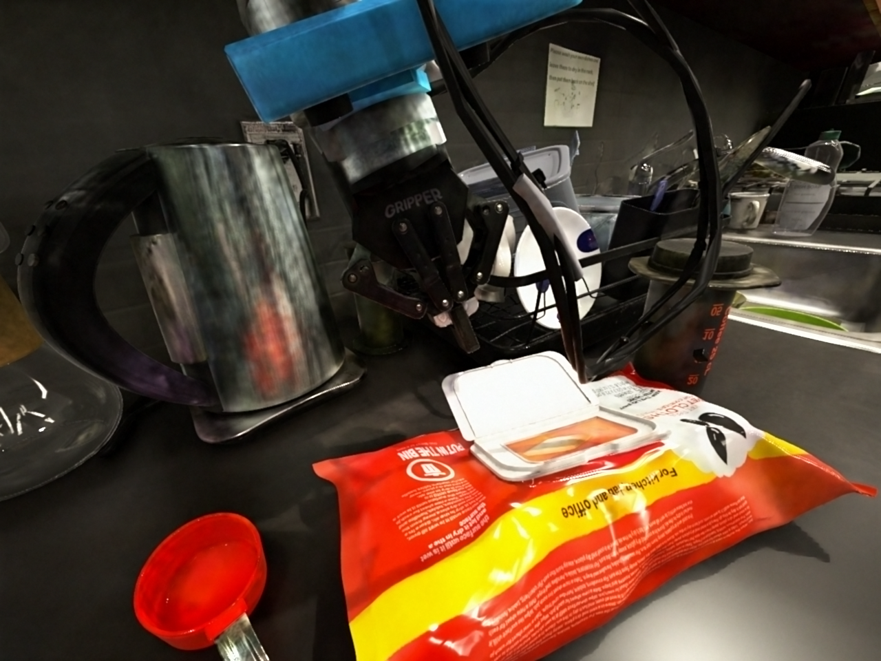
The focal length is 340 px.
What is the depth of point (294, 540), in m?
0.220
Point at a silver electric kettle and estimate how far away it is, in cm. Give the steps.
Location: (219, 202)
Edges: (124, 148), (212, 412)
Apparent span = √((212 - 124)² + (412 - 148)²) = 278 px
Real span ≈ 20.7 cm
Depth = focal length × real span / apparent span = 340 × 20.7 / 278 = 25.3 cm
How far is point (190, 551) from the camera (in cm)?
19.3
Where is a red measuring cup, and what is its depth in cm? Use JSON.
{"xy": [219, 563], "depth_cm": 19.8}
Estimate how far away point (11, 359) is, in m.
0.252
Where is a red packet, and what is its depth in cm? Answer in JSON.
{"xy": [575, 516], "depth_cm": 16.5}
